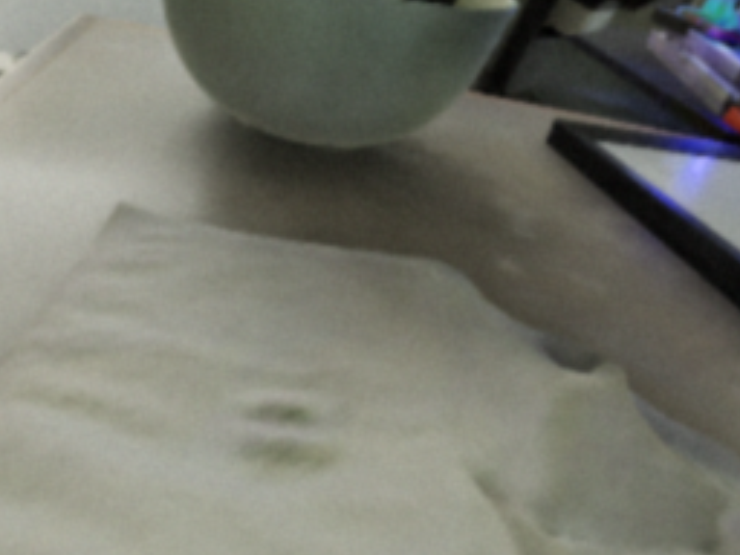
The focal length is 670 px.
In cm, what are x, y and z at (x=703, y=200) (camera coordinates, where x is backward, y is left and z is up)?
(-31.3, -14.6, 3.7)

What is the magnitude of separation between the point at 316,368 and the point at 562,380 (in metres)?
0.06

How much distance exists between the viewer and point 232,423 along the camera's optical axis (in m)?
0.14

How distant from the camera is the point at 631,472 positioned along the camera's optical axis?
15.8cm

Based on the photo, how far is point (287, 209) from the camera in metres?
0.23

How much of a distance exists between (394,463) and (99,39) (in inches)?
11.65

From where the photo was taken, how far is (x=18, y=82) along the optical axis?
26.4cm

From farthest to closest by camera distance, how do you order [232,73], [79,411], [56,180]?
[232,73], [56,180], [79,411]

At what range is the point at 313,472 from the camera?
0.14 meters

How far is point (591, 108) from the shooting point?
1.857ft

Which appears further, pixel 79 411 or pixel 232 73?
pixel 232 73

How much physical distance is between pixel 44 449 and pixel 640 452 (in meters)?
0.13

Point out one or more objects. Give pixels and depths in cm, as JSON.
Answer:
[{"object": "light green bowl", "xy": [229, 7], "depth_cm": 21.5}]

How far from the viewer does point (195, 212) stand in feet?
0.71

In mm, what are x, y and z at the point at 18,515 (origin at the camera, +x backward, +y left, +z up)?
(-112, 59, -39)

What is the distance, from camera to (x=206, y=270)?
7.30 inches

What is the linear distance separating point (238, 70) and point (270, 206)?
51mm

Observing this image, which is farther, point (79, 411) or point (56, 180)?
point (56, 180)
